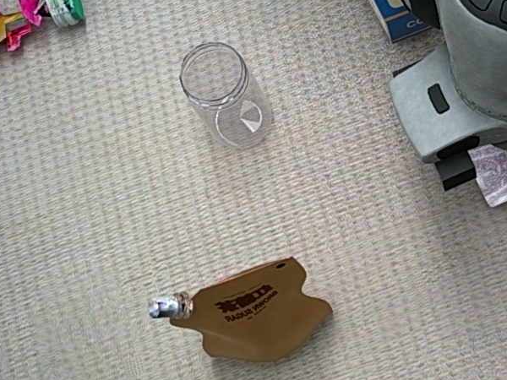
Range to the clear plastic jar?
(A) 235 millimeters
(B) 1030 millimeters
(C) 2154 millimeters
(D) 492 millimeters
B
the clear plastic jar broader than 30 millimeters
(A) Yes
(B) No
A
